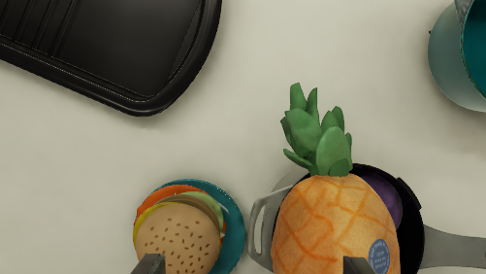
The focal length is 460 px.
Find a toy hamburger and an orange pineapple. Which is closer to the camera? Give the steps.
Toy hamburger: at (191, 254), depth ≈ 35.3 cm
Orange pineapple: at (314, 227), depth ≈ 27.3 cm
Depths: 27.3 < 35.3
Closer to the camera: orange pineapple
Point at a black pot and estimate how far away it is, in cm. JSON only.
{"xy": [412, 247], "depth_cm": 35.3}
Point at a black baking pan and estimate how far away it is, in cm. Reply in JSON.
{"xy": [146, 16], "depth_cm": 41.1}
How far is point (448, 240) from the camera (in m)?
0.351
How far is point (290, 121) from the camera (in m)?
0.326
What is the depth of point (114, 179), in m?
0.418
